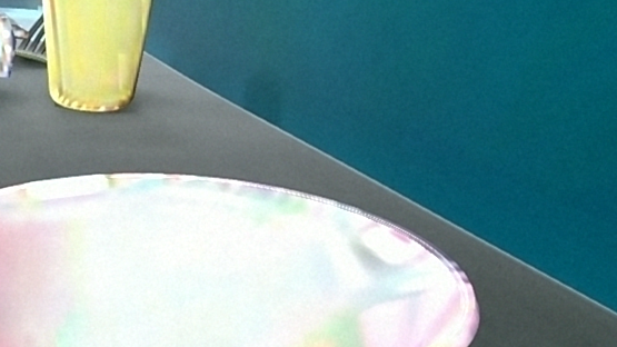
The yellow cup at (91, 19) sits forty-seven centimetres from the camera.
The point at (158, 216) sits thirteen centimetres from the camera.
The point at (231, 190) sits thirteen centimetres from the camera.
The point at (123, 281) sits thirteen centimetres from the camera.
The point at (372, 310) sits twelve centimetres from the camera.
